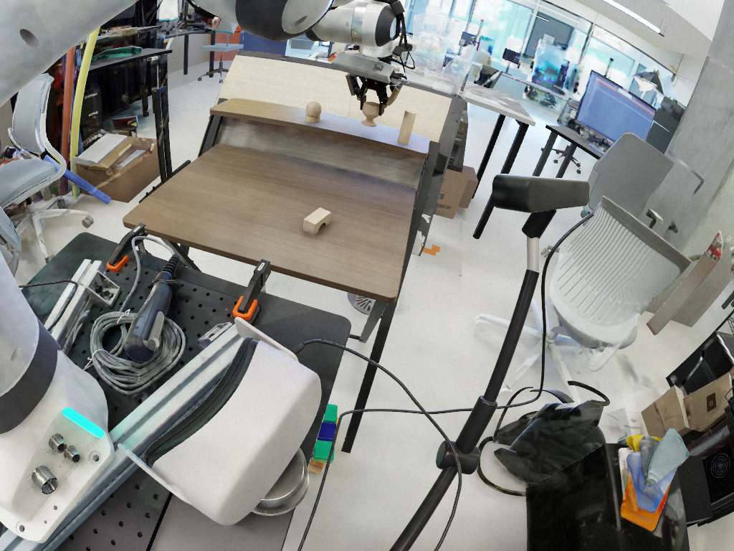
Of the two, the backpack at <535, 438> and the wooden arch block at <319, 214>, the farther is the backpack.
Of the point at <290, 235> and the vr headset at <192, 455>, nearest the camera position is the vr headset at <192, 455>.
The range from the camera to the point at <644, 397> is 56.6 inches.
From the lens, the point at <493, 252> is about 83.0 inches away.
